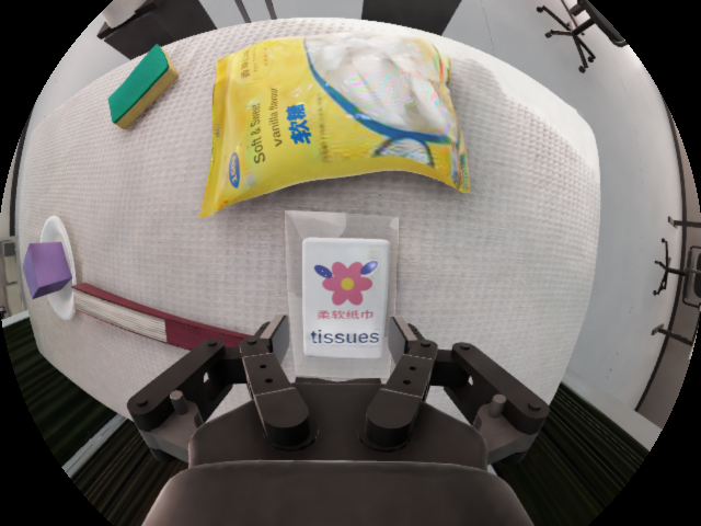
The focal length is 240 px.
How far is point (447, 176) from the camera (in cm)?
16.9
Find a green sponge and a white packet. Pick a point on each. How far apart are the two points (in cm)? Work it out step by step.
Green sponge: at (150, 79), depth ≈ 14.8 cm
White packet: at (341, 296), depth ≈ 19.4 cm
Gap in the image plane ≈ 31.4 cm
Depth gap = 19.4 - 14.8 = 4.6 cm
Straight-line distance = √(gap in the image plane² + depth gap²) = √(31.4² + 4.6²) = 31.7 cm
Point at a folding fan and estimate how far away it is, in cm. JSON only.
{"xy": [147, 318], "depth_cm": 19.7}
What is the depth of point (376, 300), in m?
0.196
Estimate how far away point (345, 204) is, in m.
0.205
